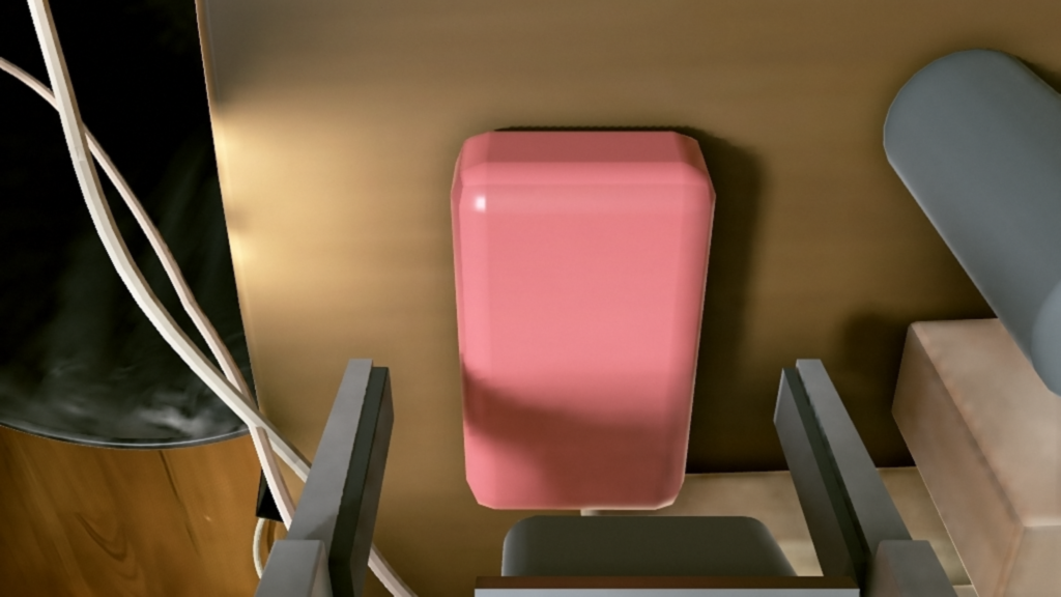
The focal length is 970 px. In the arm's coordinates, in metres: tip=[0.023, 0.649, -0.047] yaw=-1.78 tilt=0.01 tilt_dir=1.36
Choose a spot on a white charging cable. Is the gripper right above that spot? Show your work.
White charging cable: pixel (244, 406)
Going straight down, the gripper lands at: (582, 376)
Error right in the picture ≈ -0.071 m
Error up in the picture ≈ -0.024 m
Picture right, in the arm's axes = (cos(yaw), sin(yaw)) = (cos(-1.78), sin(-1.78)) = (-0.208, -0.978)
Picture up, in the arm's axes = (-sin(yaw), cos(yaw)) = (0.978, -0.208)
Move = error right × picture right + error up × picture up = -0.071 × (-0.208, -0.978) + (-0.024) × (0.978, -0.208) = (-0.009, 0.074) m
New position = tip + move = (0.023, 0.649) + (-0.009, 0.074) = (0.014, 0.723) m
Distance to move = √((-0.009)² + 0.074²) = 0.075 m
Lined up (within 0.02 m)? 0.075 ≥ 0.02, so no
